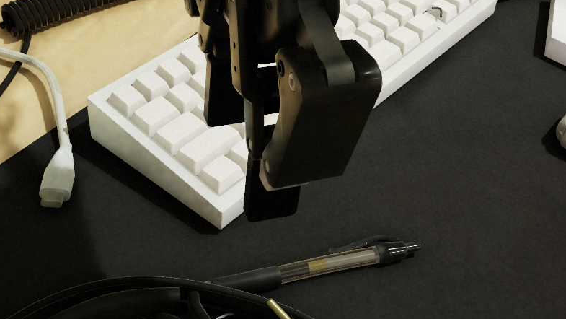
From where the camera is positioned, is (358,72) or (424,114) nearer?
(358,72)

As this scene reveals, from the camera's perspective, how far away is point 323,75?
251 millimetres

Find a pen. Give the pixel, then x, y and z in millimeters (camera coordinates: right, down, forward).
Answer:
(306, 269), at (13, 60, 461)

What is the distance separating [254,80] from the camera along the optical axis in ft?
0.965

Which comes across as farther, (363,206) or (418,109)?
(418,109)

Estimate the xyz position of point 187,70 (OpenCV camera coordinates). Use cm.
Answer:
(-6.0, -5.7, 53.4)

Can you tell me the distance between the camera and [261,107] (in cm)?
29.9

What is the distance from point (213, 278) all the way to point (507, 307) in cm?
16.5

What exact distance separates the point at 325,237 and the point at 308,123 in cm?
23.8

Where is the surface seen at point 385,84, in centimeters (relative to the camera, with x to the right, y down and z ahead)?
(7.0, -5.1, 57.0)

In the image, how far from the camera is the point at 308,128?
26.4cm

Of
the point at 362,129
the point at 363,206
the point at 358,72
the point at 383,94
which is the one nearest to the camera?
the point at 358,72

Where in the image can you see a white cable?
(63, 182)

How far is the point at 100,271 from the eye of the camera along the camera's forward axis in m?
0.463

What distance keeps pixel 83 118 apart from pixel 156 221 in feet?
0.340

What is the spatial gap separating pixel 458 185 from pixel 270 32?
290 mm

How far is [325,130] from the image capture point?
0.879 feet

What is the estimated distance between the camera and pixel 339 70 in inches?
9.98

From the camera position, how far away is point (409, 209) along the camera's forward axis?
1.685 ft

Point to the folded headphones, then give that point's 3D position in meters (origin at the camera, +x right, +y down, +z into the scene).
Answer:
[137,308], at (-0.070, 0.072, 0.407)
